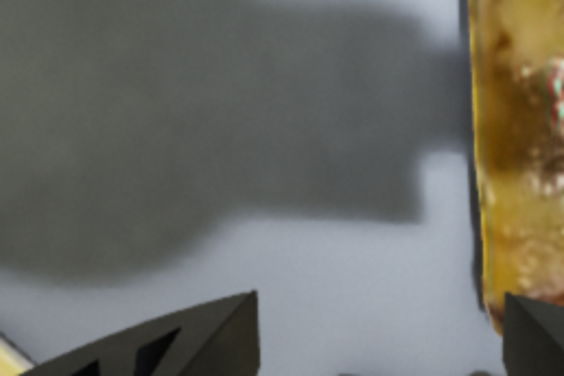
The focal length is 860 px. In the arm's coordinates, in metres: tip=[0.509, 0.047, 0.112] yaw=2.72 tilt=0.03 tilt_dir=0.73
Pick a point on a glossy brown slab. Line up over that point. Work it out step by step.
Glossy brown slab: pixel (521, 81)
Where the gripper would land: (376, 210)
Error right in the image ≈ 0.025 m
Error up in the image ≈ 0.030 m
Image right, in the arm's axes = (cos(yaw), sin(yaw)) = (cos(2.72), sin(2.72)) = (-0.912, 0.409)
Image up, in the arm's axes = (-sin(yaw), cos(yaw)) = (-0.409, -0.912)
Move = error right × image right + error up × image up = 0.025 × (-0.912, 0.409) + 0.030 × (-0.409, -0.912) = (-0.035, -0.017) m
New position = tip + move = (0.509, 0.047) + (-0.035, -0.017) = (0.474, 0.030) m
Distance to move = √((-0.035)² + (-0.017)²) = 0.039 m
Already lined up (within 0.02 m)? 0.039 ≥ 0.02, so no
